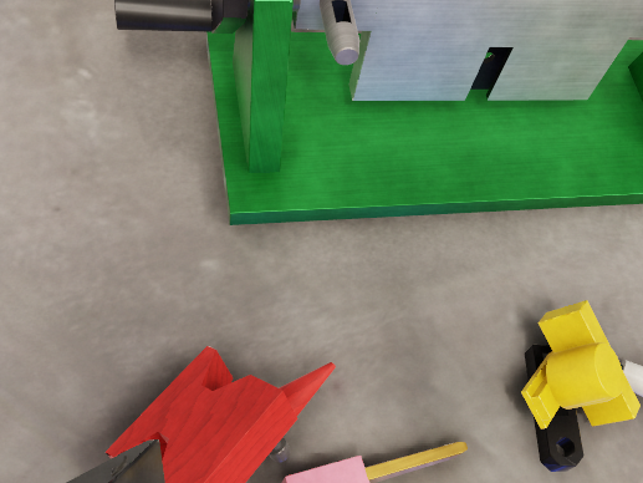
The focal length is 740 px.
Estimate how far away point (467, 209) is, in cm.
35.0
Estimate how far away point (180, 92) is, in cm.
34.6
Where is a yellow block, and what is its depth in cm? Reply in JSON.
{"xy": [572, 341], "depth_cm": 30.0}
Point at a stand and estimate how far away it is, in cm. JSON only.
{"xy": [519, 59], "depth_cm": 33.1}
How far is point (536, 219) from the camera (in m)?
0.362
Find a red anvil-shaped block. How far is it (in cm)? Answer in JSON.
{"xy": [220, 415], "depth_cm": 25.4}
